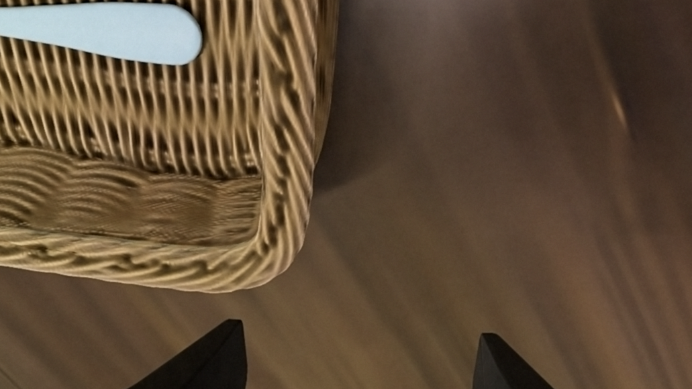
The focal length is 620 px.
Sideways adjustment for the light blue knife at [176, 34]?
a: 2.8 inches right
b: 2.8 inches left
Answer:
b: 2.8 inches left
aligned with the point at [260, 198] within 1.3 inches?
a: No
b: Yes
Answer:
a: No
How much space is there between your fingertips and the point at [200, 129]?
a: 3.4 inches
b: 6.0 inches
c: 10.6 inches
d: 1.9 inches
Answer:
b: 6.0 inches
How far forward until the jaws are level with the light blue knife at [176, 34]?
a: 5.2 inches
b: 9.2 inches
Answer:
a: 5.2 inches
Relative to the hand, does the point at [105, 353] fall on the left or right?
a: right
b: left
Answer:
b: left
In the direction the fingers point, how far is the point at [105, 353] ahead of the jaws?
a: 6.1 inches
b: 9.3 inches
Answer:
a: 6.1 inches
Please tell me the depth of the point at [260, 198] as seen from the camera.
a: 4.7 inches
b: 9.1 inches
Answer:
b: 9.1 inches
